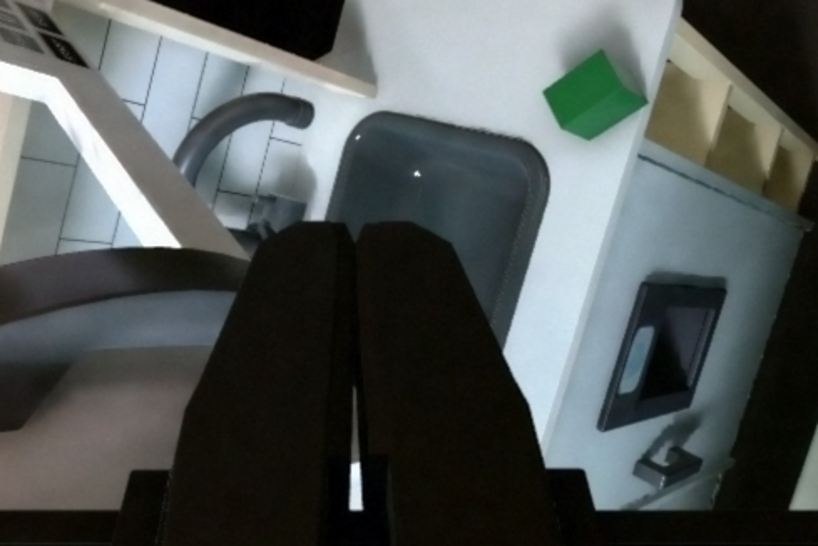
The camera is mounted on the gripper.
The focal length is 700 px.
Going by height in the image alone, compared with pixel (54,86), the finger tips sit lower.
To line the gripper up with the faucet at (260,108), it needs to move 6.3 cm left.
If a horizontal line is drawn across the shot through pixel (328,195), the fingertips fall below it.
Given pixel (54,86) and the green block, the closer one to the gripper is pixel (54,86).
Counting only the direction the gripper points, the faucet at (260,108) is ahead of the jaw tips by 32.0 cm.
